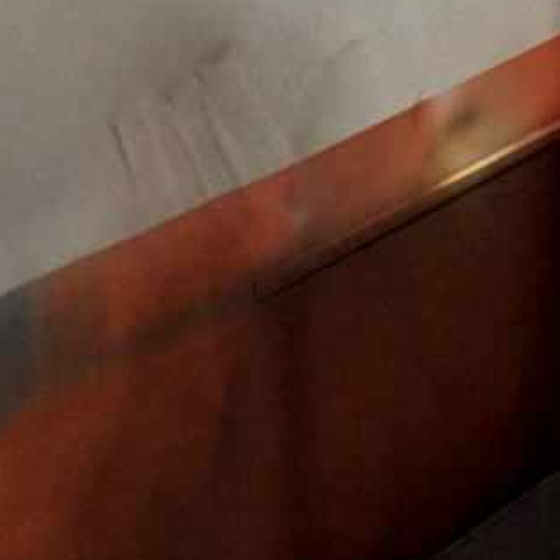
range to the spot at (124,392): 3.20 m
the spot at (169,156) camera depth: 3.09 m
sensor-to-spot at (251,127) distance: 3.20 m
farther object (the spot at (403,2) | the spot at (84,18)): the spot at (403,2)
depth of the spot at (471,355): 3.85 m
distance camera to the spot at (228,122): 3.15 m
the spot at (169,156) → the spot at (124,392) length: 0.38 m
3D dist the spot at (471,355) to the spot at (403,2): 0.79 m
